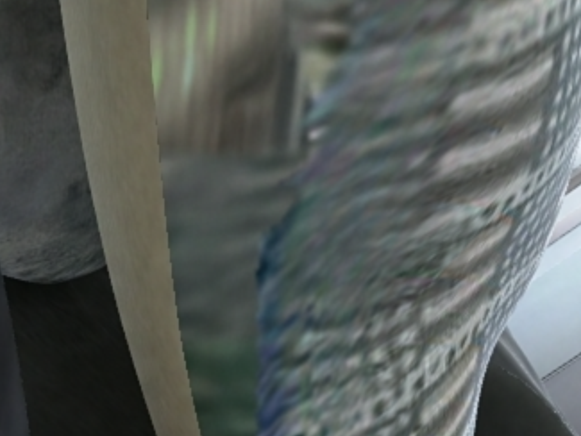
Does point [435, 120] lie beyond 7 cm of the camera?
yes
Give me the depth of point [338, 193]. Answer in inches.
Roughly 5.6 in from the viewpoint.
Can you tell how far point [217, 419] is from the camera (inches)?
Maybe 6.1 in.
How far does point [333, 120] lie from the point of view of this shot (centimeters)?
Point [333, 120] sits about 13.2 cm away.
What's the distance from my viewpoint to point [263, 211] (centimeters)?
It's about 13.9 cm away.
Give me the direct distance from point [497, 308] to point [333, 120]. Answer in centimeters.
Roughly 9.3 cm in a straight line.
